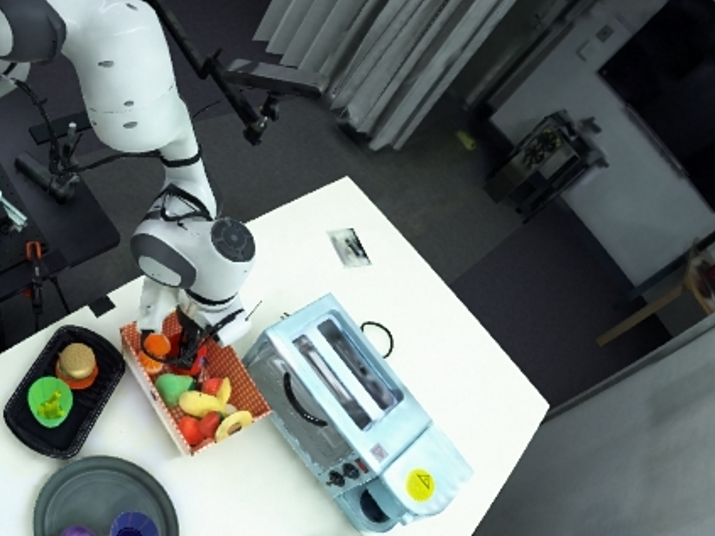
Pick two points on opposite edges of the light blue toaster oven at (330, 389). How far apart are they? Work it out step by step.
True span ≈ 43.7 cm
Opposite edges: (278, 321), (427, 517)
Apparent span = √((427 − 278)² + (517 − 321)²) = 246 px
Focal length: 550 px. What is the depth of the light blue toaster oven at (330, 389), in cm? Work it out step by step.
Distance = focal length × true span / apparent span = 550 × 43.7 / 246 = 97.7 cm
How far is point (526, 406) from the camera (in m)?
1.50
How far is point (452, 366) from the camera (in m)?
1.43
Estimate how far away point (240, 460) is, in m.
1.01
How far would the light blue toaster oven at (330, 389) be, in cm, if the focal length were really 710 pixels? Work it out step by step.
Distance = focal length × true span / apparent span = 710 × 43.7 / 246 = 126.1 cm
